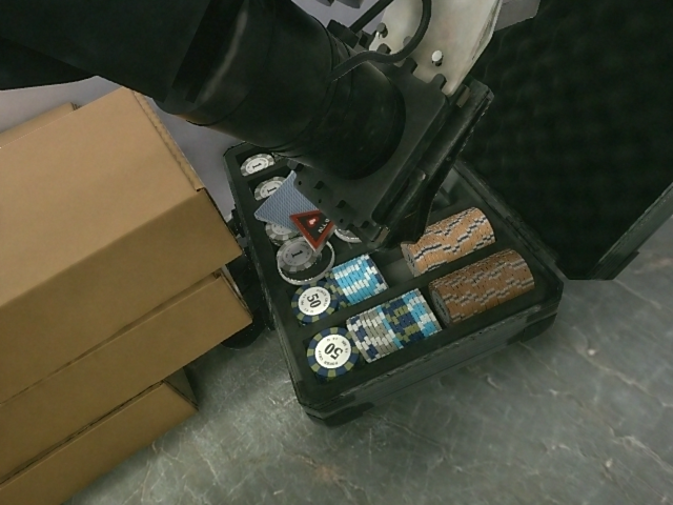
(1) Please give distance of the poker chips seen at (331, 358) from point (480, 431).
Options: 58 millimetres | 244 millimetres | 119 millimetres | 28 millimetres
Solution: 119 millimetres
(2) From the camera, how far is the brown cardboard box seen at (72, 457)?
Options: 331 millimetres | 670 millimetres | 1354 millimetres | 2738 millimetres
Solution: 331 millimetres
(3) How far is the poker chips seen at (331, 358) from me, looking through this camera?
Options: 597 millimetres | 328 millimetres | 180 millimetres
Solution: 328 millimetres
